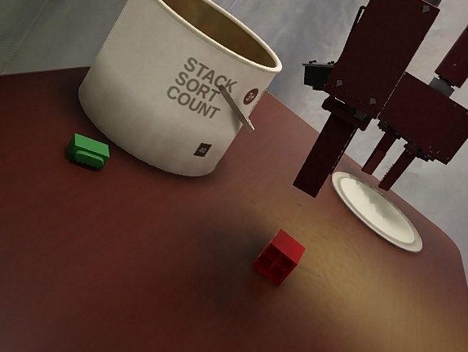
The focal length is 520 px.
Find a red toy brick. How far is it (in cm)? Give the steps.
Position in the image: (275, 252)
Edge pixels: (265, 276), (294, 239)
Apparent size = √((294 − 265)² + (276 − 239)²) = 47 px
True size ≈ 4.8 cm
Depth = focal length × true size ÷ apparent size = 520 × 4.8 ÷ 47 = 53.1 cm
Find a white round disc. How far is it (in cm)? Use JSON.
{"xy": [387, 225], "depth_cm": 78.9}
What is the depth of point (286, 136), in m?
0.855
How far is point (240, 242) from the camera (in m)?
0.508
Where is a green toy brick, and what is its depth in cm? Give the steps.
Position in the image: (89, 155)
Edge pixels: (67, 144), (109, 158)
Apparent size = √((109 − 67)² + (158 − 144)²) = 44 px
True size ≈ 3.7 cm
Depth = focal length × true size ÷ apparent size = 520 × 3.7 ÷ 44 = 43.7 cm
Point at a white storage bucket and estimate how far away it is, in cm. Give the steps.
Position in the image: (180, 119)
Edge pixels: (105, 40), (250, 121)
Apparent size = √((250 − 105)² + (121 − 40)²) = 166 px
True size ≈ 16.3 cm
Depth = focal length × true size ÷ apparent size = 520 × 16.3 ÷ 166 = 51.1 cm
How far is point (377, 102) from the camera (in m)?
0.360
